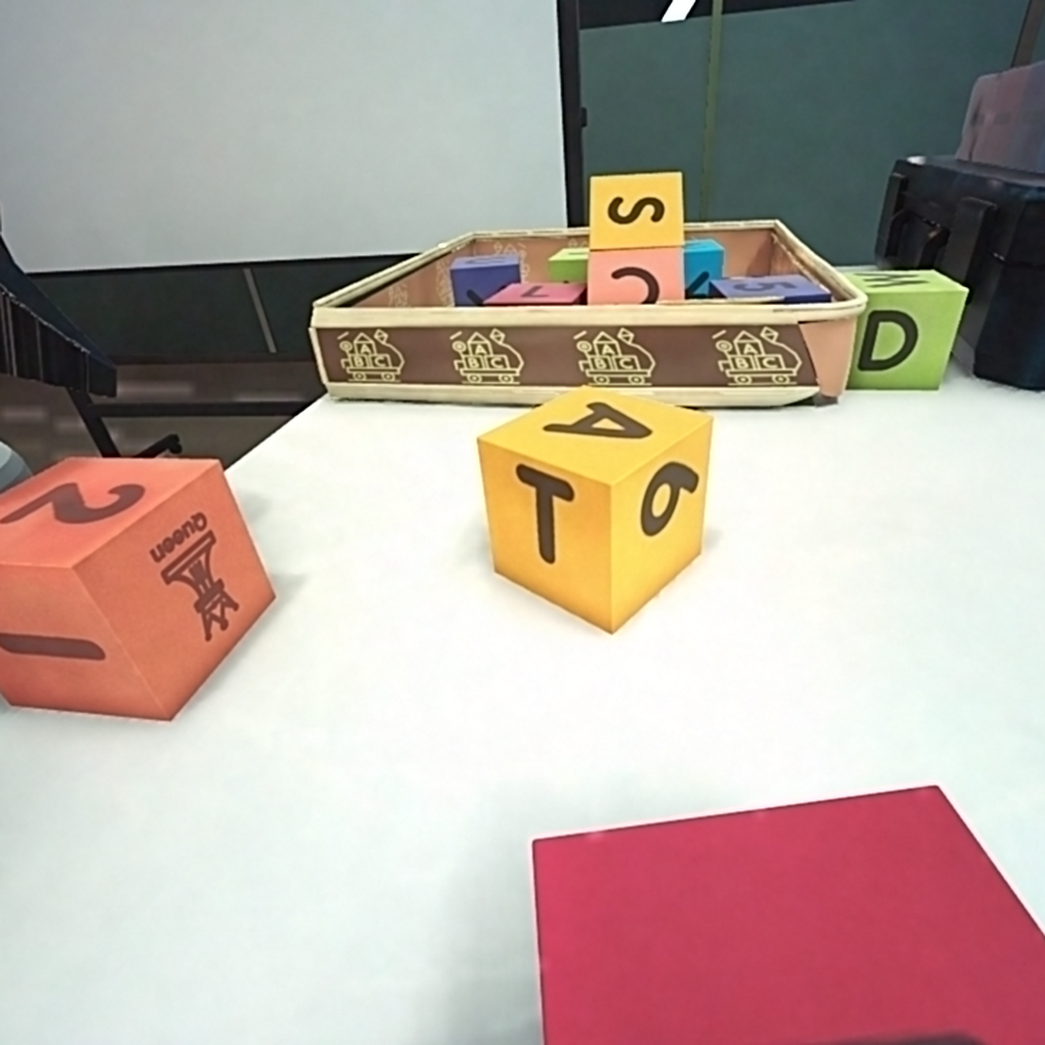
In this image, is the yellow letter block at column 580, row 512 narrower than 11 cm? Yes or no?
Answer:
yes
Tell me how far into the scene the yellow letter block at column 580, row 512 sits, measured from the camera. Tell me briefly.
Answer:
Maybe 15.1 cm.
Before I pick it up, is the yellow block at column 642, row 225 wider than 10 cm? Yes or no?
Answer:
no
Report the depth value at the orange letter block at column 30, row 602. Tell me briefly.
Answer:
Roughly 13.1 cm.
